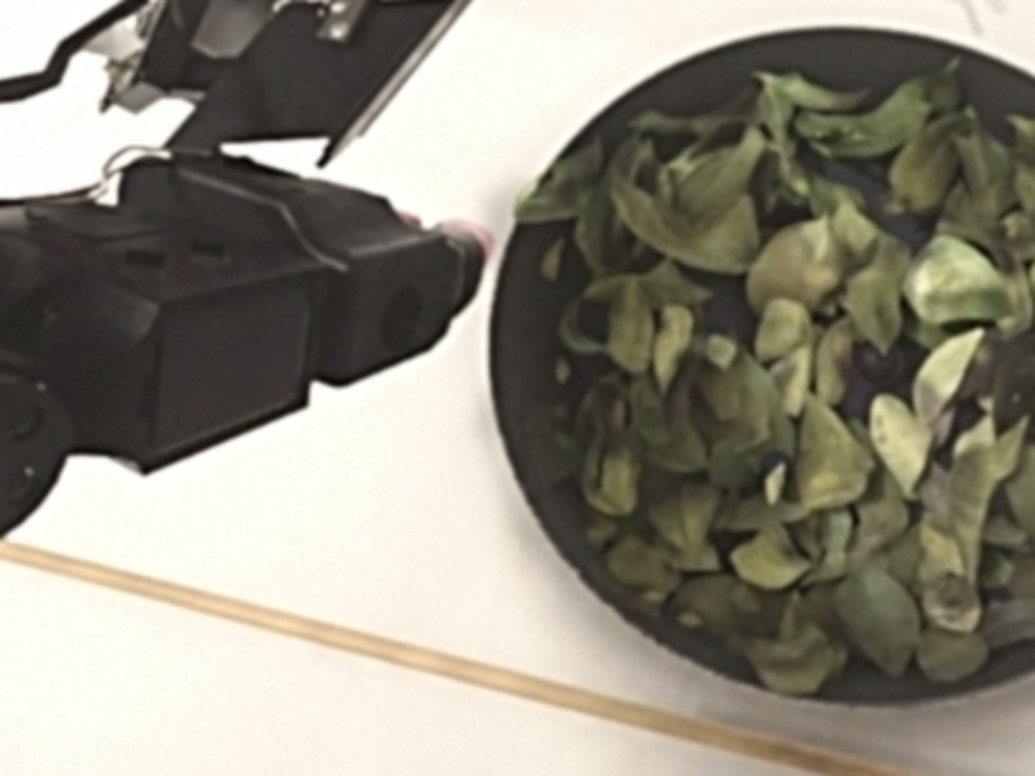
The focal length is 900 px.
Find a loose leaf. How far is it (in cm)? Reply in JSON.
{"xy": [872, 284], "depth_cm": 29.2}
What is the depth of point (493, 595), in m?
0.289
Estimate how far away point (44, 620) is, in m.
0.304
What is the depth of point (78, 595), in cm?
30.6
